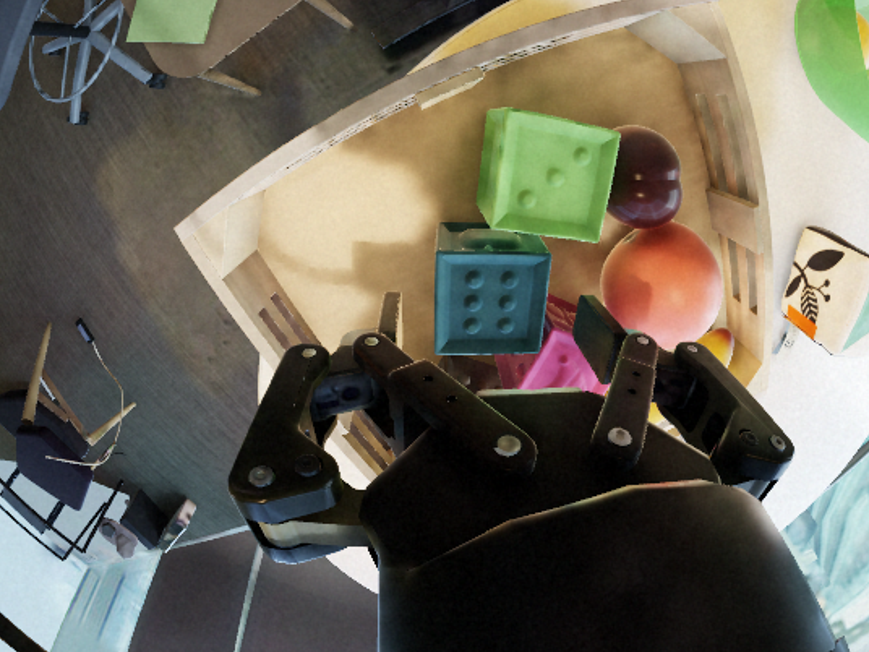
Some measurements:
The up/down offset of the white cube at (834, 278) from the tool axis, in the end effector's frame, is 2.2 cm up.
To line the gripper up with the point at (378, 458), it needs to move 6.2 cm left.
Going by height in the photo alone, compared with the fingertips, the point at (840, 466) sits lower.
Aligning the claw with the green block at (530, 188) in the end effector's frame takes 1.8 cm right and 5.1 cm up.
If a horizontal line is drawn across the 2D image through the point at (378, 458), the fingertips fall above it.
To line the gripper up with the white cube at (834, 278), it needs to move 26.9 cm right.
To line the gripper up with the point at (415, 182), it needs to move 3.2 cm left.
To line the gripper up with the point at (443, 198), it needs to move 1.7 cm left.
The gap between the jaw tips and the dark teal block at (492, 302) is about 1.8 cm.
